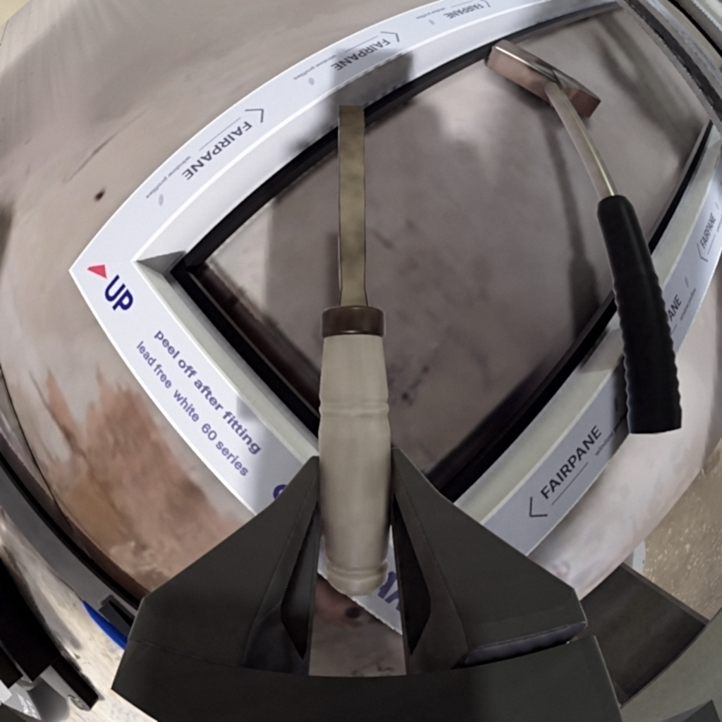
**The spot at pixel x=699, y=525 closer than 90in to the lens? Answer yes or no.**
Yes

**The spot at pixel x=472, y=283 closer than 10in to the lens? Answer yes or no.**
Yes

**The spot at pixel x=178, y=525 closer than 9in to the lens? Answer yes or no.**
Yes

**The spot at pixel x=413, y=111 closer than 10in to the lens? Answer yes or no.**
Yes

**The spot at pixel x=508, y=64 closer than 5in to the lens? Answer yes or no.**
No

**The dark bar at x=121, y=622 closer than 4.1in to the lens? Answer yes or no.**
No

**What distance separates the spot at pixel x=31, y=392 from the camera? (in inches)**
About 6.4in

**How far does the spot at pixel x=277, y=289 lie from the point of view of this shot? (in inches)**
About 6.6in

